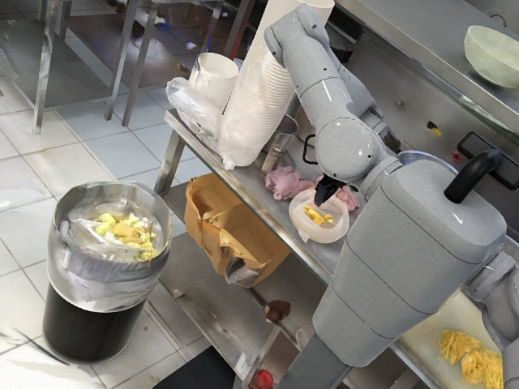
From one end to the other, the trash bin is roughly 0.63 m.
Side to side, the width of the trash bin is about 0.33 m.
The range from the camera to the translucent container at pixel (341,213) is 1.58 m.
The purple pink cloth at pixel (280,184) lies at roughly 1.61 m from the camera.
